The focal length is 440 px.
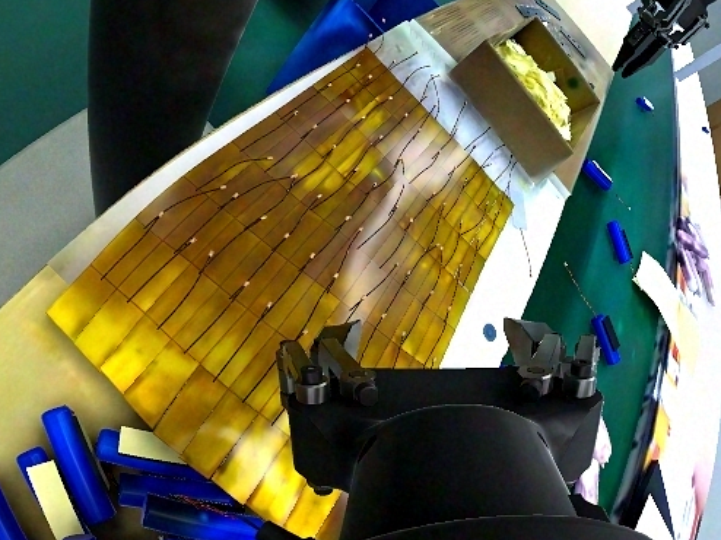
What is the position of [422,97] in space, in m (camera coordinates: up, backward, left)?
(0.179, -0.431, -0.063)

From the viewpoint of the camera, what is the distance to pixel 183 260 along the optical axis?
27.0 cm

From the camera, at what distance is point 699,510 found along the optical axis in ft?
1.715

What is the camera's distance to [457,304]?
36.6 centimetres

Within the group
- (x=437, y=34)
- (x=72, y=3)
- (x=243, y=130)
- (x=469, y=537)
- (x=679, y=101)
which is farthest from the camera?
(x=679, y=101)

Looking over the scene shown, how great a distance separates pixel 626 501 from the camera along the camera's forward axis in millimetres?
433

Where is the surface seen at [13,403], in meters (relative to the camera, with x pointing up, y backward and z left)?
(-0.080, -0.196, 0.203)

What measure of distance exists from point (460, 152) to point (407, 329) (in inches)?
8.22

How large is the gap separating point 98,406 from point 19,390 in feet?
0.168

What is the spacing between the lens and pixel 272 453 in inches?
9.58

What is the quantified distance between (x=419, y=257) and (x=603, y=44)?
0.941 metres

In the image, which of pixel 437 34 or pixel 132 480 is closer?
pixel 132 480

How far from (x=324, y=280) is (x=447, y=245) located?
13.2 centimetres

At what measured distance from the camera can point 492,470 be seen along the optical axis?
0.067 m

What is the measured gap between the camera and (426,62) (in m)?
0.468

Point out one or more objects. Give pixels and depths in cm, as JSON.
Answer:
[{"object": "brown cardboard box", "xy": [531, 121], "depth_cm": 43.3}]

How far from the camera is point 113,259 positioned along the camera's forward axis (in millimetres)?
247

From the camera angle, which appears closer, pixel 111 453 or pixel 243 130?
pixel 111 453
